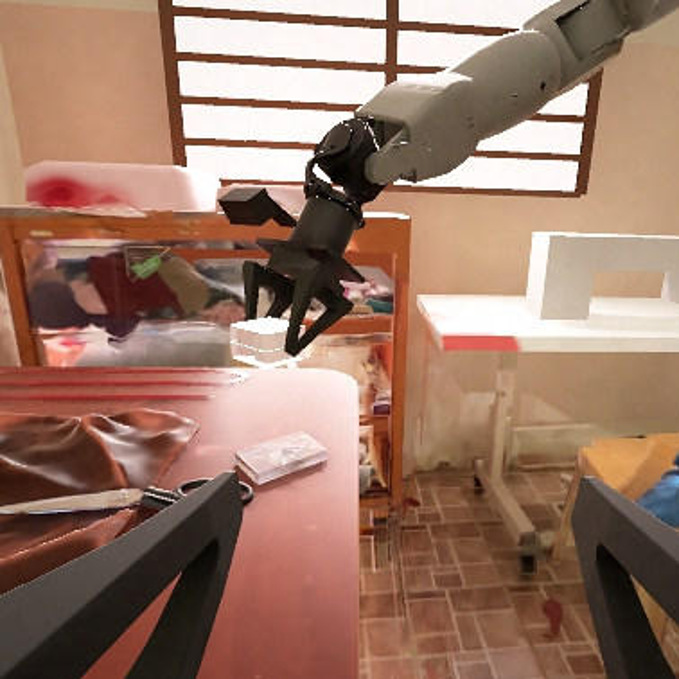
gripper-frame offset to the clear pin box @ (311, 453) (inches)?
It's 3.9 in left, 9.0 in down and 11.6 in forward.
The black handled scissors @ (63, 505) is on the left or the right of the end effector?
Left!
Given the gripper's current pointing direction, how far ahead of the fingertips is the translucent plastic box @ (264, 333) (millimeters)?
Roughly 302 mm ahead of the tips.
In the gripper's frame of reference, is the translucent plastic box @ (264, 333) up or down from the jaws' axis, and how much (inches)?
It's 3.9 in down.
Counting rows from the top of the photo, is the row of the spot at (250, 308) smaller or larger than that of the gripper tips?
The row number is smaller for the spot at (250, 308).
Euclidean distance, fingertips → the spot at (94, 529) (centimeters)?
Something like 34.9 cm.
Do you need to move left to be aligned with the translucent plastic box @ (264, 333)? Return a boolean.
true
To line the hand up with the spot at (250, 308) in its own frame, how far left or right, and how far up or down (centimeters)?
The sideways and vertical offset from the gripper's axis to the spot at (250, 308) is 16.0 cm left and 9.7 cm down.
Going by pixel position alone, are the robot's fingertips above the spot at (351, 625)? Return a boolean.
True.
